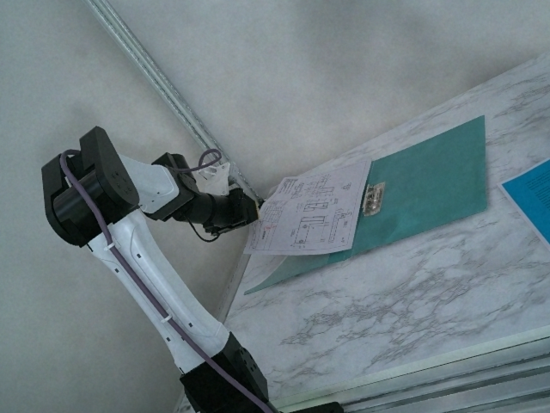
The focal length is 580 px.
Give an estimate of the distance between the white printed paper sheet seen at (304, 224) and the spot at (423, 66).
Options: 43.3 centimeters | 29.1 centimeters
Answer: 43.3 centimeters
Does the spot at (229, 110) appear deeper in the image than the spot at (271, 230)?
Options: No | Yes
Answer: Yes
In this picture, how far from the camera is the white printed paper sheet seen at (304, 224)?
Options: 111.4 centimeters | 56.0 centimeters
Answer: 111.4 centimeters
please estimate depth for the green folder seen at (418, 179)
Options: 173.4 centimeters | 106.0 centimeters | 464.2 centimeters | 283.7 centimeters
Answer: 106.0 centimeters
What distance separates the spot at (143, 140) from the camera?
Options: 126.1 centimeters | 89.4 centimeters | 177.7 centimeters
Answer: 126.1 centimeters
Measure the spot at (271, 230) to the green folder seen at (418, 179), straight line.
Options: 17.9 centimeters | 29.3 centimeters | 78.8 centimeters | 48.0 centimeters
Answer: 29.3 centimeters
